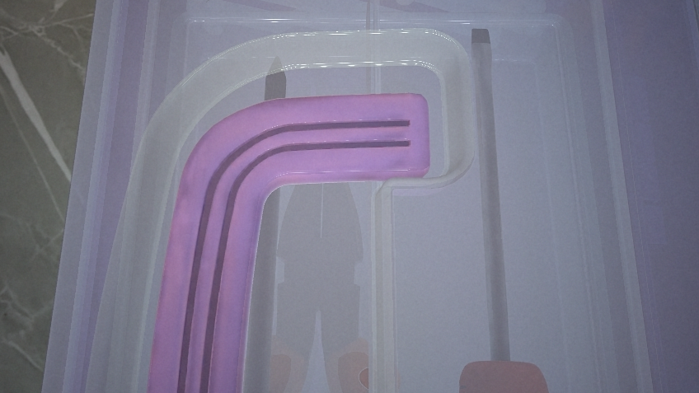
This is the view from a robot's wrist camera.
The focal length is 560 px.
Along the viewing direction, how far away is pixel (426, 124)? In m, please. It's roughly 0.12 m from the lens.
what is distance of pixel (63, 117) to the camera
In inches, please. I'd estimate 10 in.
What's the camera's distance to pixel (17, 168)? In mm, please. Roughly 242 mm.
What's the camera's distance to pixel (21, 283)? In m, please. The depth is 0.23 m.
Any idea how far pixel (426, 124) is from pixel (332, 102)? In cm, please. Best guess: 2 cm.
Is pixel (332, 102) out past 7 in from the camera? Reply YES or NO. NO
